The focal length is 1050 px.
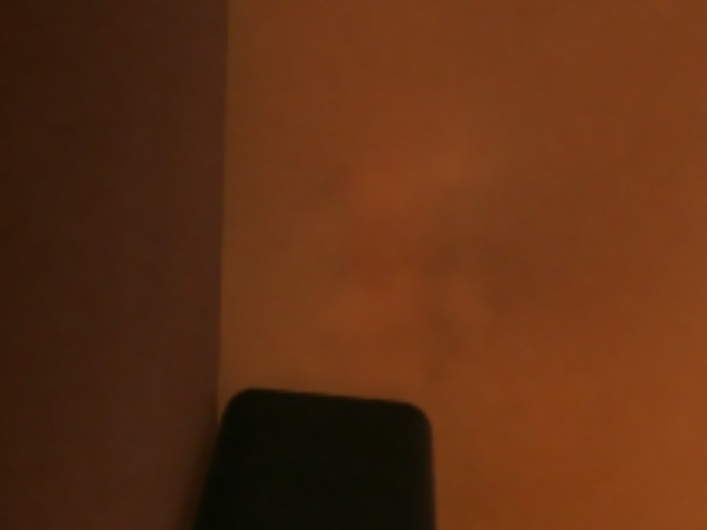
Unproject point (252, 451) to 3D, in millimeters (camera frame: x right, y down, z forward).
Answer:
(-108, 198, 1124)

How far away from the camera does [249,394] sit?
1.221m

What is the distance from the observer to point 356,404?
1.219 meters

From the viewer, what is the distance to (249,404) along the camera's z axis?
1203mm

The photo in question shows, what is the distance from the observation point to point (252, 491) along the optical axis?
1.065 metres

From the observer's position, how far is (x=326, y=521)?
1.034 meters

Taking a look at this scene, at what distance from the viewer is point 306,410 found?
119.9 centimetres

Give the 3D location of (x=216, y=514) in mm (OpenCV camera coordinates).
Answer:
(-136, 244, 1032)

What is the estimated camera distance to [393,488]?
1089 millimetres

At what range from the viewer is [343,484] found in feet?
3.566

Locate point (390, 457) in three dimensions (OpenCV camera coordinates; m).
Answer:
(0.038, 0.206, 1.134)

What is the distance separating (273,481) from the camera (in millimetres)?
1082
